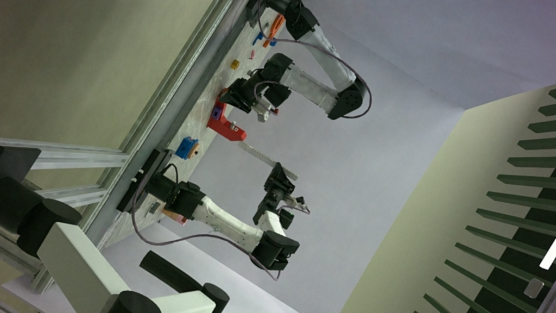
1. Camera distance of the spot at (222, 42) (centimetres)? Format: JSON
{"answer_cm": 108.8}
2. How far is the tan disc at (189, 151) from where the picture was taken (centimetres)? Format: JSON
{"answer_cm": 135.8}
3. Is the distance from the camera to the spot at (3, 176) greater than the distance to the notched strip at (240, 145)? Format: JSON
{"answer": false}
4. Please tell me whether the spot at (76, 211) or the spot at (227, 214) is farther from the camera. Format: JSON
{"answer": "spot at (227, 214)"}
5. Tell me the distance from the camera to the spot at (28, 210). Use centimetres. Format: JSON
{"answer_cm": 49.4}
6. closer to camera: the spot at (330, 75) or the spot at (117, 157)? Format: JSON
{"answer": "spot at (117, 157)"}
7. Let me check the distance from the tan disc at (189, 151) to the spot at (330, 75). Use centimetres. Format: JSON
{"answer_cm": 50.3}
